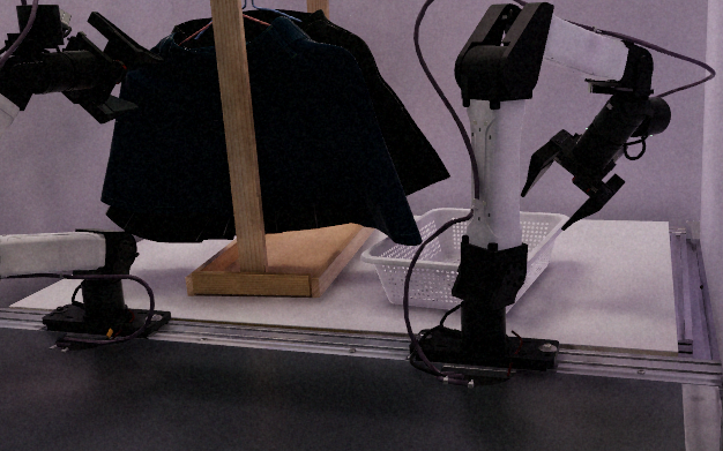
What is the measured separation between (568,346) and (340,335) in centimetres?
33.5

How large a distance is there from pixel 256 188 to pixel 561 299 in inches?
20.88

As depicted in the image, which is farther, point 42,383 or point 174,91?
point 174,91

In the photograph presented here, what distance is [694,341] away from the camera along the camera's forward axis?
125.0 centimetres

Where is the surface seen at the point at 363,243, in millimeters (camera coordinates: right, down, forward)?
(4, 38, 1725)

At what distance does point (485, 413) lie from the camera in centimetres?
97.6

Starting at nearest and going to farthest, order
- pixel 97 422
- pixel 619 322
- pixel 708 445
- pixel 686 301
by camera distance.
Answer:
1. pixel 708 445
2. pixel 97 422
3. pixel 619 322
4. pixel 686 301

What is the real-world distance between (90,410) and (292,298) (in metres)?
0.444

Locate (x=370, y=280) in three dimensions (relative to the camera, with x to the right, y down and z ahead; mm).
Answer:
(16, 99, 1486)

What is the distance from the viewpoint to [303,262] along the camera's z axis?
160.2 cm

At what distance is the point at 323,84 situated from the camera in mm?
1356

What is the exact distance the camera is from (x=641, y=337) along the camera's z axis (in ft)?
3.820

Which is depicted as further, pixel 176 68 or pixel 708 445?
pixel 176 68

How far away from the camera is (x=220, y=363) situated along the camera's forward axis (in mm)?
1167

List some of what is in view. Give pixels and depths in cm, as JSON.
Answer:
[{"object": "dark blue garment", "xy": [291, 110], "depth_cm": 138.0}, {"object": "wooden clothes rack", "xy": [258, 269], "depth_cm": 143.0}]

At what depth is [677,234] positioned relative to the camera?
5.624ft

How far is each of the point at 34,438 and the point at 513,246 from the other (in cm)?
63.4

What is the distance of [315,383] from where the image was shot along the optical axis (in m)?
1.085
